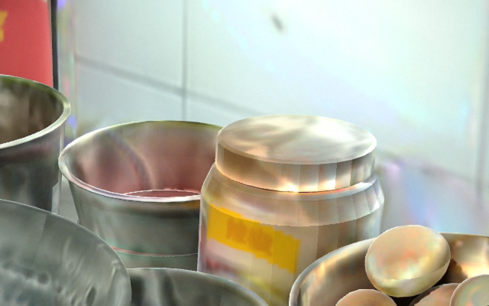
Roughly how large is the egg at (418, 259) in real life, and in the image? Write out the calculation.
True size: about 5.1 cm
Edge pixels: (365, 263), (449, 258)
Size in pixels = sqrt((449 - 365)^2 + (263 - 258)^2) = 84 px
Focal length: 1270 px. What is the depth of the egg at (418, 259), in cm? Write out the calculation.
Depth = focal length * true size / size in pixels = 1270 * 5.1 / 84 = 77.1 cm
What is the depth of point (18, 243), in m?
0.671
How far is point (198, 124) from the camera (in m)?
0.986
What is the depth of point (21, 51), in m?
1.104
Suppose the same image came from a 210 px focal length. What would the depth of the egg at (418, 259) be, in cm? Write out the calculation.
Depth = focal length * true size / size in pixels = 210 * 5.1 / 84 = 12.8 cm
